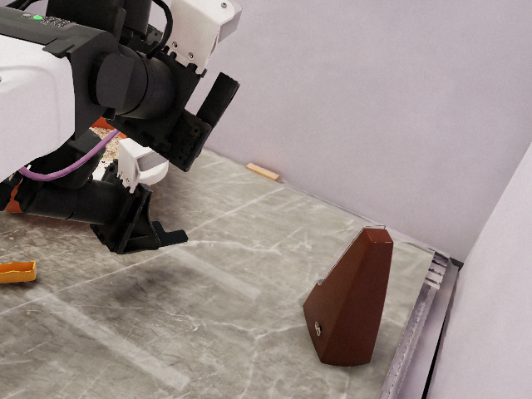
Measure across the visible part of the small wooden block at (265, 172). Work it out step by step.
Physical size ≈ 7.6 cm
Endpoints: (247, 165), (278, 178)
Apparent size = √((278 − 247)² + (178 − 165)²) = 34 px
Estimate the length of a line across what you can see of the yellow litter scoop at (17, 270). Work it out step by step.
Physical size ≈ 2.9 cm
Endpoints: (17, 261), (18, 281)
Apparent size = √((18 − 17)² + (281 − 261)²) = 20 px
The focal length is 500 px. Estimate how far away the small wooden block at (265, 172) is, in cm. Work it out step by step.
Depth = focal length × physical size / apparent size = 500 × 7.6 / 34 = 111.8 cm
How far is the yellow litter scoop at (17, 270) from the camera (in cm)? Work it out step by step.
Depth = focal length × physical size / apparent size = 500 × 2.9 / 20 = 72.5 cm
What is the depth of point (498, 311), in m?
0.542
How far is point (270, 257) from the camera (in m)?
0.866
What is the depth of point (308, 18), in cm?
92.4
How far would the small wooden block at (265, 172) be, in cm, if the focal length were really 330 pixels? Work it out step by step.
Depth = focal length × physical size / apparent size = 330 × 7.6 / 34 = 73.8 cm
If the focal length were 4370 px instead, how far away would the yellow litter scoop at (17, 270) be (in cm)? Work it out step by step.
Depth = focal length × physical size / apparent size = 4370 × 2.9 / 20 = 633.6 cm
